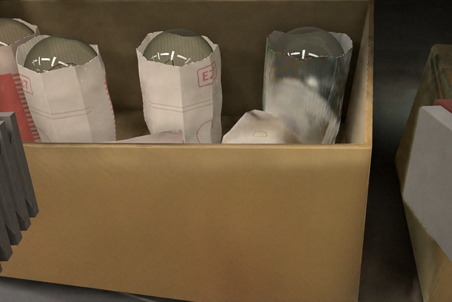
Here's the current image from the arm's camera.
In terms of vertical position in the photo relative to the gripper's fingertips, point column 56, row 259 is further down.
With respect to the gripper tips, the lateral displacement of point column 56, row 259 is 7.7 cm left.
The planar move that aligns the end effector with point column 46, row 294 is 9.5 cm left and 14.8 cm down.
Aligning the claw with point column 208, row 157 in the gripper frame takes 0.1 cm left and 3.9 cm down.
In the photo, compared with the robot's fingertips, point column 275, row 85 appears higher.
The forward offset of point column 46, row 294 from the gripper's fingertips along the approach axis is 11.7 cm.
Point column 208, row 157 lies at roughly 16.3 cm from the camera.
